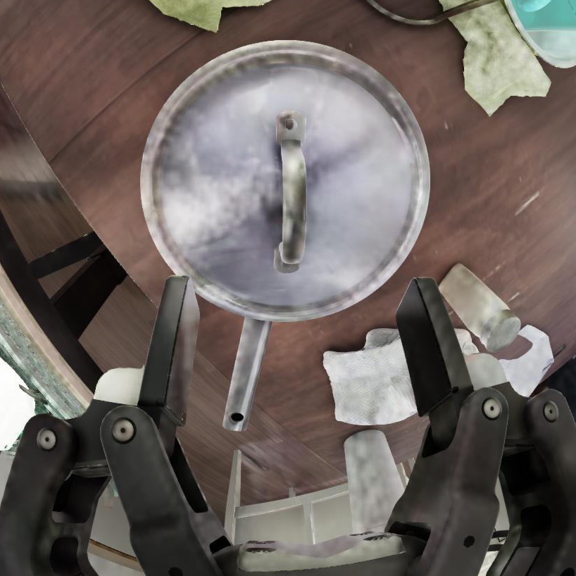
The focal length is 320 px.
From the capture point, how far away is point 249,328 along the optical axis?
0.830ft

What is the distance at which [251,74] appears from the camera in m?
0.15

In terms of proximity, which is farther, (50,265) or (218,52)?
(50,265)

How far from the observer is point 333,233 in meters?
0.21

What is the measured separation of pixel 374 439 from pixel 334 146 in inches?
17.85

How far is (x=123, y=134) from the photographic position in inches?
9.46

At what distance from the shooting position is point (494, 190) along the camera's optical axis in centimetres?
28.8

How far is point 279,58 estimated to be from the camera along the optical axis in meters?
0.15

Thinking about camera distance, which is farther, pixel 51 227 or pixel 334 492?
pixel 334 492

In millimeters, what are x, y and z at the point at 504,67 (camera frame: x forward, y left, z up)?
(195, -204, 186)

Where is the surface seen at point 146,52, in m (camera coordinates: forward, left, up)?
(0.203, 0.122, 0.198)

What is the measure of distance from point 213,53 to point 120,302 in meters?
1.24

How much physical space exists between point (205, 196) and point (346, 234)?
0.309 ft

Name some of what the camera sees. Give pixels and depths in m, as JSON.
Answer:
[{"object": "metal pot lid", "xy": [310, 234], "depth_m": 0.205}]

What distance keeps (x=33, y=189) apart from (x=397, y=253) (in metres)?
1.36

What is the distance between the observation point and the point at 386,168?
0.19m

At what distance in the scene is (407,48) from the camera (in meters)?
0.21
